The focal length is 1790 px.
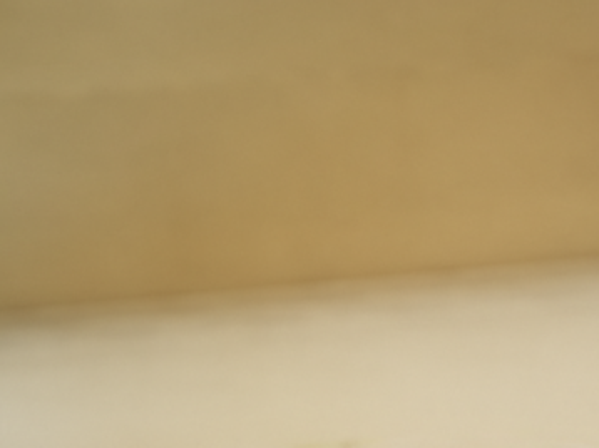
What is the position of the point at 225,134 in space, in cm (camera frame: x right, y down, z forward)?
(-2.2, -2.6, 52.1)

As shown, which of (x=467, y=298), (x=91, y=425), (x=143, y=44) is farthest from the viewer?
(x=467, y=298)

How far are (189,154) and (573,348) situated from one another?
0.434ft

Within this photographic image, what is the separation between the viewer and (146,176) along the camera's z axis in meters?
0.527

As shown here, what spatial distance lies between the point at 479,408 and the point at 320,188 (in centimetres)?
8.1

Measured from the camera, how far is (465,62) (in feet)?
1.687

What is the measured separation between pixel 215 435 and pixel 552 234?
12.3 cm

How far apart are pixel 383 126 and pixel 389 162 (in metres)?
0.014

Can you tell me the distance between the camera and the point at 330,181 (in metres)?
0.536

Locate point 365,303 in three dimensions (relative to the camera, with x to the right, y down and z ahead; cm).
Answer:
(2.1, 2.5, 56.3)

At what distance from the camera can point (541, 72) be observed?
519 millimetres

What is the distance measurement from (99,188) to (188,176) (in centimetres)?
2.6

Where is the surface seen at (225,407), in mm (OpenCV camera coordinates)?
(-22, 55, 535)

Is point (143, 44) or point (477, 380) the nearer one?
point (143, 44)

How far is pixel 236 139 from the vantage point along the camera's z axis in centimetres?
52.2

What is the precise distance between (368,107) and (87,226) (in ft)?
0.302

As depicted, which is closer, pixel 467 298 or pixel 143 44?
pixel 143 44

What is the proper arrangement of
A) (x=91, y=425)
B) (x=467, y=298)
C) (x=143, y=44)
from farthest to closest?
(x=467, y=298) > (x=91, y=425) > (x=143, y=44)

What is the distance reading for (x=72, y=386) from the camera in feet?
1.779

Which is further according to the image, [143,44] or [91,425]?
[91,425]

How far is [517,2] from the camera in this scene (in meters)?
0.502

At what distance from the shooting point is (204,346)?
21.80 inches

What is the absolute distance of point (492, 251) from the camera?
56.0cm
